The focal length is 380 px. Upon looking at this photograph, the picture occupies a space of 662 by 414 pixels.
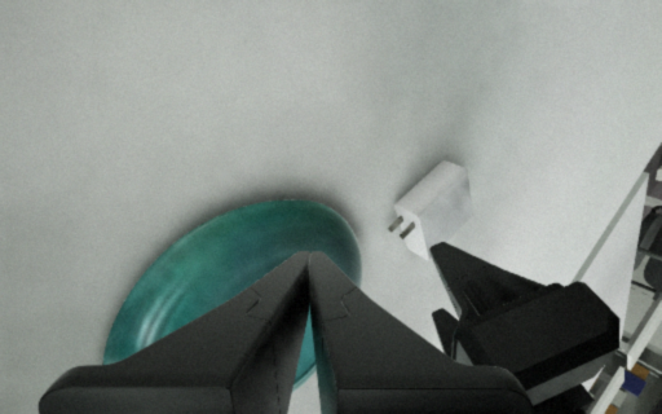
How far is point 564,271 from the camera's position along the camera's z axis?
0.702 m

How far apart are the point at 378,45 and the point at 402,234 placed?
138 mm

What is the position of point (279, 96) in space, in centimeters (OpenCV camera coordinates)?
(-2.8, -6.1, 21.0)

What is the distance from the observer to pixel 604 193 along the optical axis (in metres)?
0.671

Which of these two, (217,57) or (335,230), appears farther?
(335,230)

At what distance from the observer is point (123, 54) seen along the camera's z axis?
0.158 m

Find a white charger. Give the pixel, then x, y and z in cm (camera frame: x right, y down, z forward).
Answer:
(444, 194), at (8.9, -1.0, 30.2)

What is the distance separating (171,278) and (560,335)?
7.03 inches

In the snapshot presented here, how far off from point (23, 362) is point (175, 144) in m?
0.125

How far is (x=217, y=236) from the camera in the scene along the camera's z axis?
204 millimetres

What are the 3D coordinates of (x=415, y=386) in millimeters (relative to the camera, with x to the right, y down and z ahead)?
(12, 25, 54)

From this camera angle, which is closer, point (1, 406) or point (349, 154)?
point (1, 406)

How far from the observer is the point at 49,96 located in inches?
5.85

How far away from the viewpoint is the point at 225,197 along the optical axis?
0.213 m

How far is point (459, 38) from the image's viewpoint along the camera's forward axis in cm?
28.2

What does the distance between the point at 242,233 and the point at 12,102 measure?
4.36 inches

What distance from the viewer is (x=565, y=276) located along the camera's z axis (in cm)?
72.1

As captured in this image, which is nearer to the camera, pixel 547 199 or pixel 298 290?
pixel 298 290
